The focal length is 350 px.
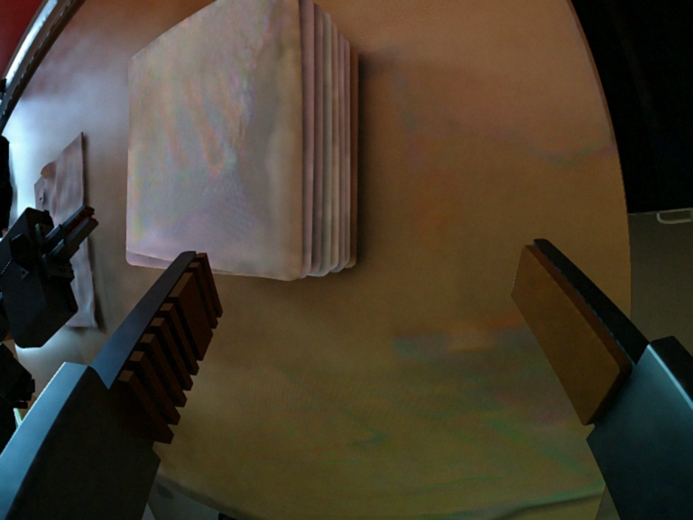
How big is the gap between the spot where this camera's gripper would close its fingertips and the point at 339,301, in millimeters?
186

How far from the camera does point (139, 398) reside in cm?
4.1

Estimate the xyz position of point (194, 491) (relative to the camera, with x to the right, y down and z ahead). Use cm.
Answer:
(-21.4, 32.6, 38.6)

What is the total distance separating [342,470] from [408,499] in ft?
0.213

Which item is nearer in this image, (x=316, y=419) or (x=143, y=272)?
(x=316, y=419)

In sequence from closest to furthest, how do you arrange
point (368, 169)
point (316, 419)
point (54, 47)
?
point (368, 169), point (316, 419), point (54, 47)

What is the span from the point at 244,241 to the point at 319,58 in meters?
0.109

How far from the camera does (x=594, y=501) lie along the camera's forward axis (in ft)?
0.604

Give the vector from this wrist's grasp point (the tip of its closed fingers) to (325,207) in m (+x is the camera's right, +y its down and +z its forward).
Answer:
(-0.017, -0.033, 0.122)

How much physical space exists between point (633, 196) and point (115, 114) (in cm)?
65.1

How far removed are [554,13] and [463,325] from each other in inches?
9.05

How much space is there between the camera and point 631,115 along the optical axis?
0.259 metres

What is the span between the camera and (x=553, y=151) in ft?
0.612

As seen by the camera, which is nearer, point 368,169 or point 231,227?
point 231,227

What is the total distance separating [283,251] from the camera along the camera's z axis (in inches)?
6.57

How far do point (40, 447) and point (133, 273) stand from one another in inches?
16.38

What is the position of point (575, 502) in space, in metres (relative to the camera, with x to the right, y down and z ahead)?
(0.184, 0.195, 0.191)

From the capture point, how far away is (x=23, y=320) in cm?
25.4

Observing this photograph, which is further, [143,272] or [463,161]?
[143,272]

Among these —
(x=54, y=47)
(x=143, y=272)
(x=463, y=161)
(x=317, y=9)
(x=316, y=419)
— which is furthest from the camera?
(x=54, y=47)

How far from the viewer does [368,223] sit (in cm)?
24.3

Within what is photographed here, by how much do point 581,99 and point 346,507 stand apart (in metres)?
0.388

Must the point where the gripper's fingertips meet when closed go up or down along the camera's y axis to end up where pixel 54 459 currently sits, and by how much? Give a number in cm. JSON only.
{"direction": "down", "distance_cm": 1.9}

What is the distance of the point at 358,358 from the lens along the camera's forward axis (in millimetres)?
257

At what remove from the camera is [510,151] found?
0.198 m

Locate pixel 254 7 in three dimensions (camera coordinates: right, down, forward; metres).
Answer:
(-0.048, -0.130, 0.144)

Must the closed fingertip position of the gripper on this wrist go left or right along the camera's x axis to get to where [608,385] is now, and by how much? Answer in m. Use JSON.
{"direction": "right", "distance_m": 0.034}
